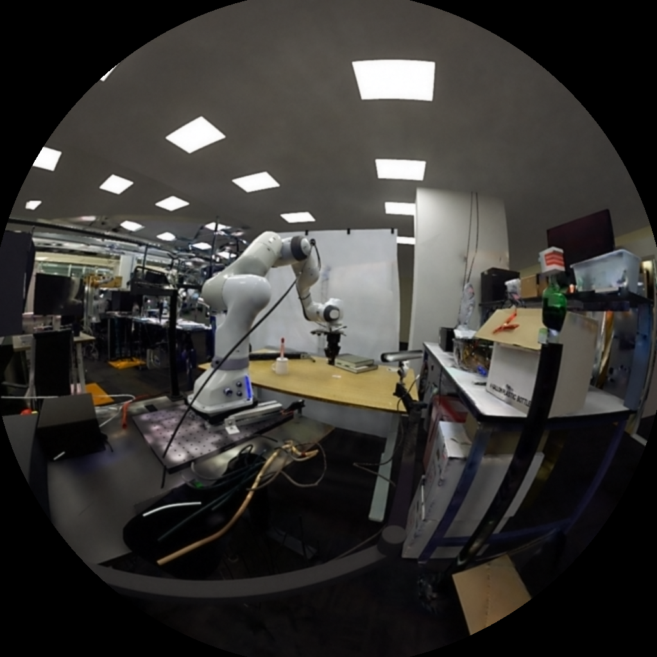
[request] What's the z-distance of the large tub at pixel 584,272 from the camera, in mm?
[reply] 569
[request] Guess how far the spot at pixel 249,405 is from the lens. In mm, please.
[reply] 660
[request] The spot at pixel 246,330 is how far from the large tub at pixel 584,272, in mm?
[reply] 1434
[request] If you stretched a string from the spot at pixel 169,496 straight to the spot at pixel 393,555, how long would it be, in mm?
[reply] 398
[request] Can you tell me which is farther away, the spot at pixel 169,496 or the spot at pixel 246,330?
[reply] spot at pixel 246,330
[request] I want to know how far the spot at pixel 393,555 is from the camera. In mm, please.
[reply] 172
[request] What's the distance to the spot at pixel 332,318 from the camera position, in mm?
[reply] 1143
[request] The spot at pixel 319,306 — depth, in mm?
[reply] 1154
